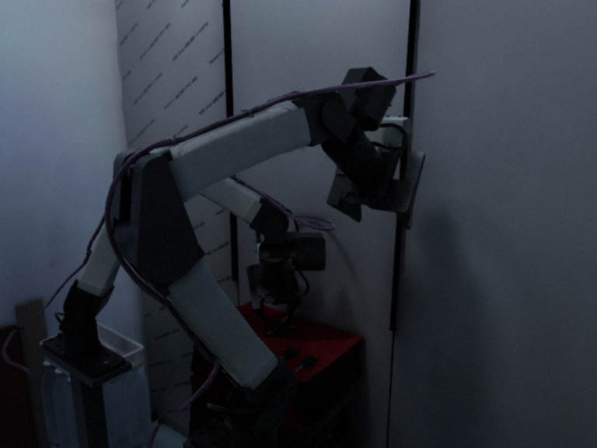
Question: Say whether the point at column 5, row 296 is located less than 30 inches from the camera that shot this. True or false?
Answer: false

Question: Between the point at column 595, row 342 and the point at column 115, row 303, which is nearer the lens?
Answer: the point at column 595, row 342

Question: Give the depth of the point at column 75, row 313 relative to the camera. I need it in inches.
Answer: roughly 33.1 inches

Question: What's the depth to the point at column 107, row 82 in inches?
Answer: roughly 50.3 inches

Question: Under 79 inches from the camera, the point at column 352, row 334? True or false?
Answer: true

Question: Depth to the point at column 189, row 314, please. I need it in inches.
Answer: roughly 19.9 inches

Question: Find the real distance, not the image one, between the point at column 352, row 334 and the point at column 107, row 82. I need it in inches.
Answer: roughly 37.7 inches

